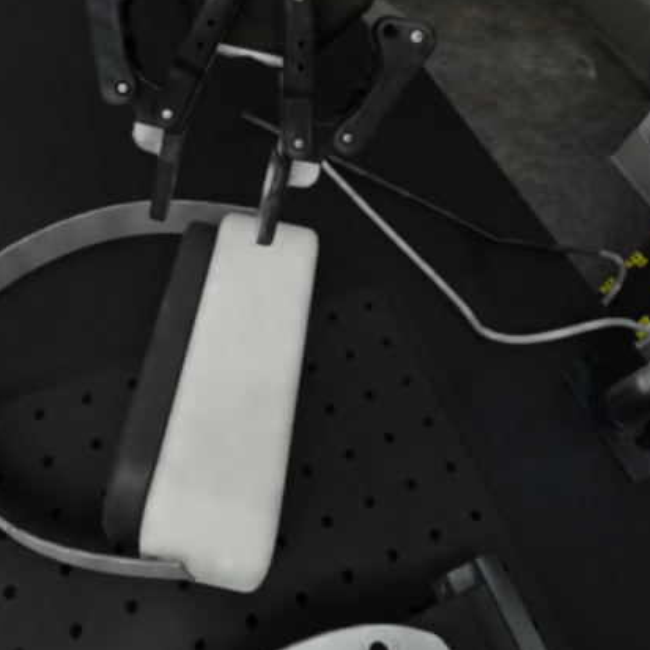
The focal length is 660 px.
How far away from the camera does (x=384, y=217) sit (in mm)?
487

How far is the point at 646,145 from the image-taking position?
1.902 metres

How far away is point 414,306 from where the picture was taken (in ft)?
1.510

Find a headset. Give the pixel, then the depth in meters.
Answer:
(233, 325), 0.331 meters

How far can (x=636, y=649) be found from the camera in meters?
0.402

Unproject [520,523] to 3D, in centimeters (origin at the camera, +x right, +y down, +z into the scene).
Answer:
(10.3, 9.7, 41.4)

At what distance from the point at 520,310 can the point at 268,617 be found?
0.801ft

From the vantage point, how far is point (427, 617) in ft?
1.081

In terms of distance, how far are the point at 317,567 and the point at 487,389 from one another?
15.0 centimetres

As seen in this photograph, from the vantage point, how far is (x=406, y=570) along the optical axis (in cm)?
38.1

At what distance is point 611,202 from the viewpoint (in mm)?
1946

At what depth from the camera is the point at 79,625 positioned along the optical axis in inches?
13.57

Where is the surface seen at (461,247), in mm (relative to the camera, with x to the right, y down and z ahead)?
(97, -62, 488)
